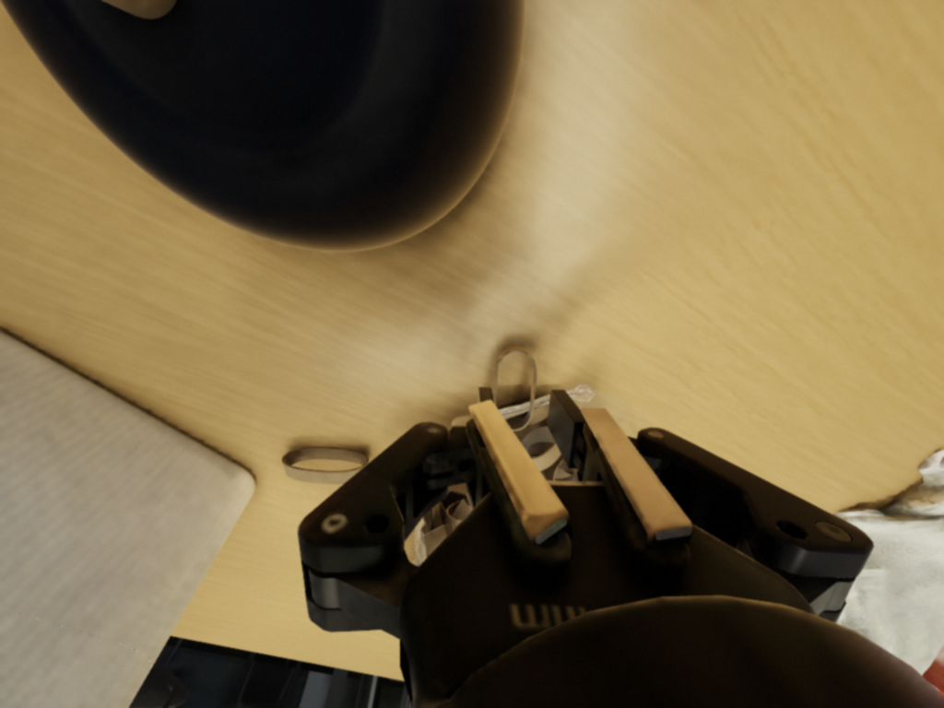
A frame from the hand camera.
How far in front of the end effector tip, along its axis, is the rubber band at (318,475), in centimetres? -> 3.9
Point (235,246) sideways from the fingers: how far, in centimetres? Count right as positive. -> -15.0
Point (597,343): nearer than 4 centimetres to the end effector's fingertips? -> No
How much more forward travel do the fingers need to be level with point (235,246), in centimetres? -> 2.9
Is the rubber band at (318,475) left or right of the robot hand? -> left
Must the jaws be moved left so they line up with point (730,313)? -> No
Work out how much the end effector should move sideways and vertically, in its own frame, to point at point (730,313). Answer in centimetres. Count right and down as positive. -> [12.9, -4.2]
